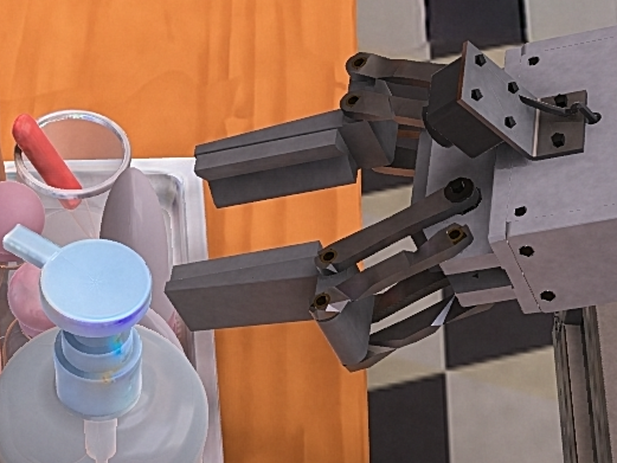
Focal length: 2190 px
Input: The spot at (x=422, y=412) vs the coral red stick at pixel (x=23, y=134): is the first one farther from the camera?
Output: yes
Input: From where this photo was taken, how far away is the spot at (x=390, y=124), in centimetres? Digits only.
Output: 79.5
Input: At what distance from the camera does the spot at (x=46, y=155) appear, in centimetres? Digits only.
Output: 82.9
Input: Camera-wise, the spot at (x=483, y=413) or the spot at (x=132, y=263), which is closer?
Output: spot at (x=132, y=263)
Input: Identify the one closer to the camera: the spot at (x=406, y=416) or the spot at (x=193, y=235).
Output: spot at (x=193, y=235)
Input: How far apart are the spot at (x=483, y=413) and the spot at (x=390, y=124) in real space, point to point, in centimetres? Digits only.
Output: 99.4
